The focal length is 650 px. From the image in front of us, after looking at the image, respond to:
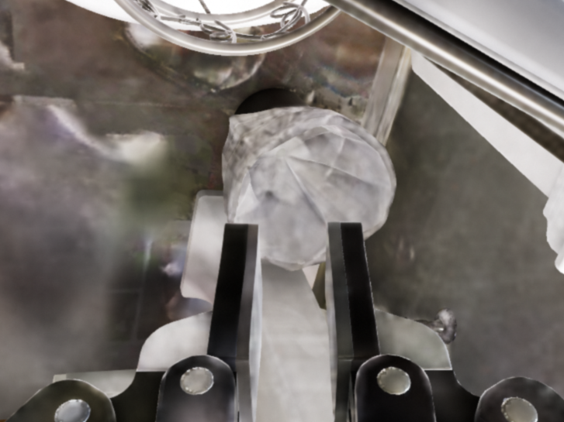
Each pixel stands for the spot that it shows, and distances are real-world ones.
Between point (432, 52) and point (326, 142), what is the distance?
104.0 centimetres

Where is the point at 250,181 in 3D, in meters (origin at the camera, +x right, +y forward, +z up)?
(-0.055, 1.124, 0.051)

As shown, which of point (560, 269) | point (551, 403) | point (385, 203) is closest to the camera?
point (551, 403)

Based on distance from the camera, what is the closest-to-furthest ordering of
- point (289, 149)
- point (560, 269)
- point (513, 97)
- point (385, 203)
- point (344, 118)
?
point (513, 97) < point (560, 269) < point (344, 118) < point (385, 203) < point (289, 149)

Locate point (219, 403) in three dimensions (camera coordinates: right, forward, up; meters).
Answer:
(-0.010, 0.099, -0.030)

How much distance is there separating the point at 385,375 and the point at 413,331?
0.057 feet

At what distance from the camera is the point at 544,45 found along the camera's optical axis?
0.368 feet

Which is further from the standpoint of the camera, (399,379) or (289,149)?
(289,149)

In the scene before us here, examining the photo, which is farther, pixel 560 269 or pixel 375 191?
pixel 375 191

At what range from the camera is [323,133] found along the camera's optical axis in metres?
1.143

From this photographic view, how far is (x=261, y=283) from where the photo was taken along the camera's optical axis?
14.5 cm

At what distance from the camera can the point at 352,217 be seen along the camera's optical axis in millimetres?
1138

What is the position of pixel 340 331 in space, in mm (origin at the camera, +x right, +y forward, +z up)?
(10, 113, -21)

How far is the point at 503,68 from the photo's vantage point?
121 millimetres

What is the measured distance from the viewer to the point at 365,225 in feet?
3.684

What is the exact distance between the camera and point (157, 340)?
11.6 cm

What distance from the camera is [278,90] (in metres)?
1.236

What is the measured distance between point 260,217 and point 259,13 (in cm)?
77.3

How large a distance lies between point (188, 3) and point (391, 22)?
635mm

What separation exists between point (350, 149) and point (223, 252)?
1007mm

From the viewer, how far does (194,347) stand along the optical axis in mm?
115

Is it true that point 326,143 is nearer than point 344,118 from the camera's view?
No

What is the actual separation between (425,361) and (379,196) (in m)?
1.014
